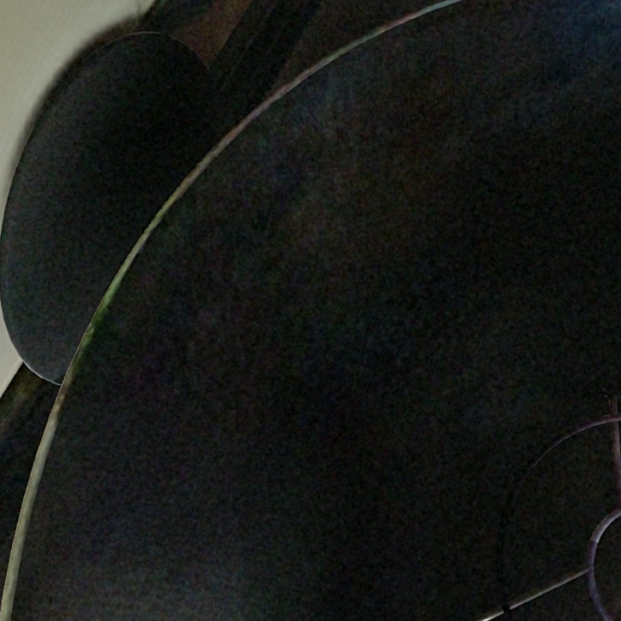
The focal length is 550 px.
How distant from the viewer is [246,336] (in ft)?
0.637

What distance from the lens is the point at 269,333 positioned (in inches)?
8.00

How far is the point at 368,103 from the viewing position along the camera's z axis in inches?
7.86

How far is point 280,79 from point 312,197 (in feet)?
0.800

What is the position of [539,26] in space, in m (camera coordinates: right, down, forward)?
(0.084, -0.104, 0.217)

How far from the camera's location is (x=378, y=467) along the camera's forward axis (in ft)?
0.827

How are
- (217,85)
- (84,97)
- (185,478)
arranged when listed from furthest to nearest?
1. (217,85)
2. (84,97)
3. (185,478)

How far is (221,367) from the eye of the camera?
187mm

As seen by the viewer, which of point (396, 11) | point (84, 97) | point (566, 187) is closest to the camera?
point (84, 97)

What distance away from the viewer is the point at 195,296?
17.2cm

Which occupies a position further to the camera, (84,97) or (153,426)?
(84,97)

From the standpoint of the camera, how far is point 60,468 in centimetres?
13.5

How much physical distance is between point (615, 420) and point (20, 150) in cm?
26.6

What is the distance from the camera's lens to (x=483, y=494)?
0.909 feet

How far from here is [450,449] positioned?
0.274 metres

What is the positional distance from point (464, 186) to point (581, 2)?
7.4cm

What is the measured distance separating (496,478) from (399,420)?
6.5cm

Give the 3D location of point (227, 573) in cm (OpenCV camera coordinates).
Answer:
(-2.9, 9.1, 18.6)

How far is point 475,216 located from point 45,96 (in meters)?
0.180

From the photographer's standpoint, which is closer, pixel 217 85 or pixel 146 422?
pixel 146 422

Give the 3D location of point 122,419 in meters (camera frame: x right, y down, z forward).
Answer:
(-0.054, 0.031, 0.153)

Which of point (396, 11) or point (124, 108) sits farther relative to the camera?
point (396, 11)

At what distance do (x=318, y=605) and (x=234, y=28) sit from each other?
12.94 inches
